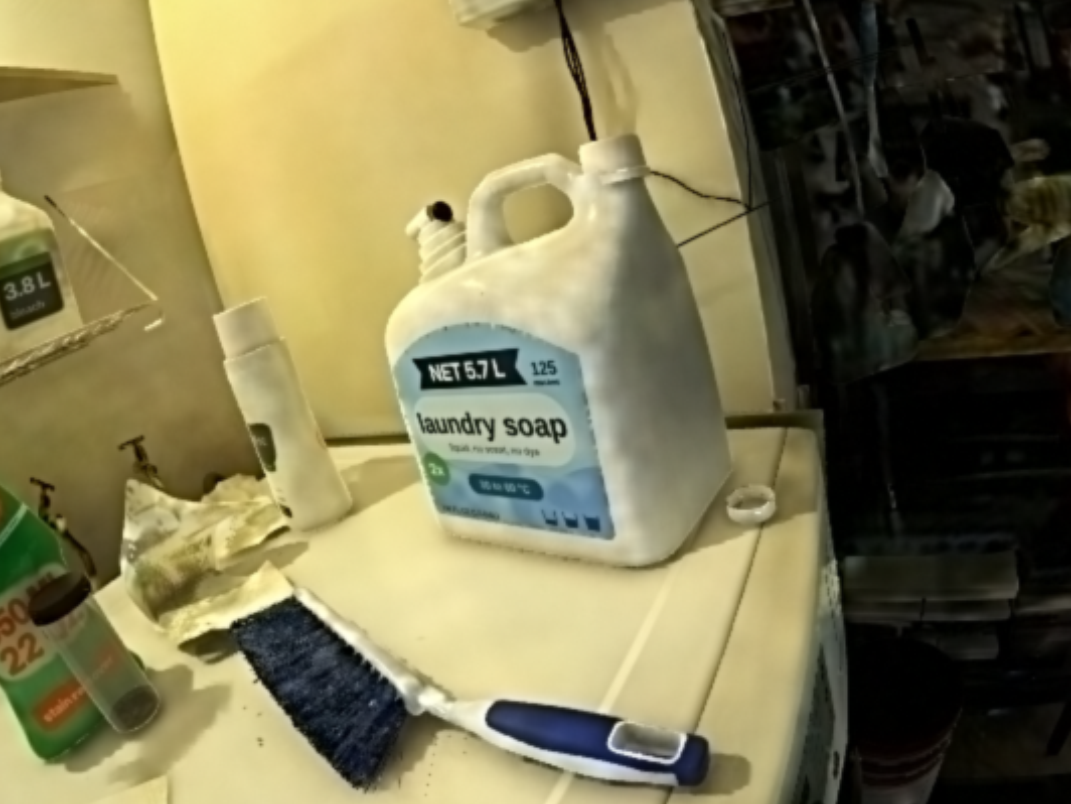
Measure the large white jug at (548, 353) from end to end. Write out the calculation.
Real span: about 26.7 cm
Edges: (502, 169), (600, 561)
Span in pixels = sqrt((600 - 502)^2 + (561 - 169)^2) = 404 px
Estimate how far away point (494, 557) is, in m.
0.424
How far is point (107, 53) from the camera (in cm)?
71.0
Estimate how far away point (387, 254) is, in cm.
75.7
